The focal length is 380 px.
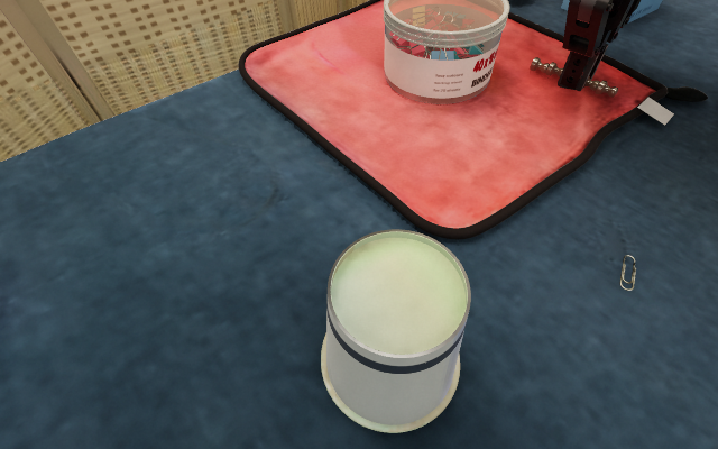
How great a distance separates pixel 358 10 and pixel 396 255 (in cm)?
39.9

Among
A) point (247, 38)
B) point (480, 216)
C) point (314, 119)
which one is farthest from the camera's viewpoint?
point (247, 38)

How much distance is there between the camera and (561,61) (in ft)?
1.272

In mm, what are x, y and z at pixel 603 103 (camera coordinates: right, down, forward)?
(219, -108, 345)

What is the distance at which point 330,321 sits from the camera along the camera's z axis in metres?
0.154

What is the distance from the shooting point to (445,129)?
0.329 metres

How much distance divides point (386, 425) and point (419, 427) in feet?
0.054

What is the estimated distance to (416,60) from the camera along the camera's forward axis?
32.1cm

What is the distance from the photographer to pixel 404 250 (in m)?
0.167

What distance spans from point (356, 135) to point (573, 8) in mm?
182

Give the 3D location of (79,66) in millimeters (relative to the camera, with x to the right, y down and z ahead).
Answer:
(-596, -336, 816)

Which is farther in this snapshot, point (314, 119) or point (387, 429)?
point (314, 119)

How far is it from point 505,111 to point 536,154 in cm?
5.7

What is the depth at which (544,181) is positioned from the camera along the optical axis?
0.284 meters

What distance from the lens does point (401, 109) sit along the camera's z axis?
34.8 cm

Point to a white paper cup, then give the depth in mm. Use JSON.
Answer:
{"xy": [406, 336], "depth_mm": 143}

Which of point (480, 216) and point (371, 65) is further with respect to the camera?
point (371, 65)

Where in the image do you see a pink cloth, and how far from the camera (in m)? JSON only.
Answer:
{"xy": [472, 157], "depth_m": 0.307}

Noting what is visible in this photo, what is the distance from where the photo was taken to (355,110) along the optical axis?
34.9cm

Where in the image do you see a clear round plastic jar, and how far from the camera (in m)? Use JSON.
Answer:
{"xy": [450, 81], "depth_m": 0.329}
